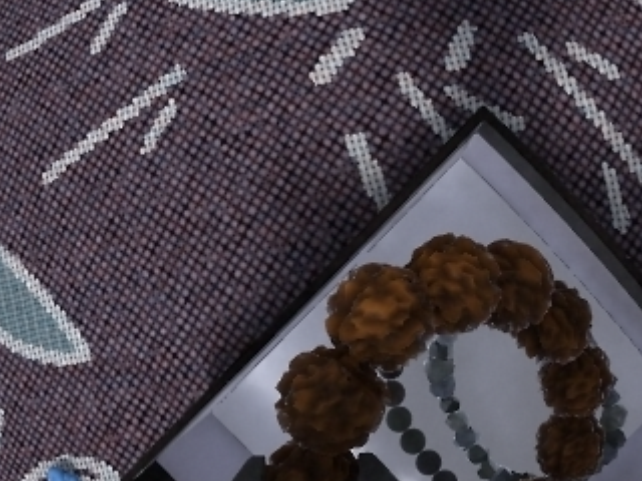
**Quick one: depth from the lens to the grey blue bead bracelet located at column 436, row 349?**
160 mm.

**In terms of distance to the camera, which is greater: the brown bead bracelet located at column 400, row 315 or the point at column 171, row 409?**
The point at column 171, row 409.

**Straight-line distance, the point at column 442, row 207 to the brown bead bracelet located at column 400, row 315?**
73 mm.

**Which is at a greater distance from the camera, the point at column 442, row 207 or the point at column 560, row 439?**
The point at column 442, row 207.

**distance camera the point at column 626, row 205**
164 mm.

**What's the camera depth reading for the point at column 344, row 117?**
177 mm.

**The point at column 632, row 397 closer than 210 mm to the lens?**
Yes.

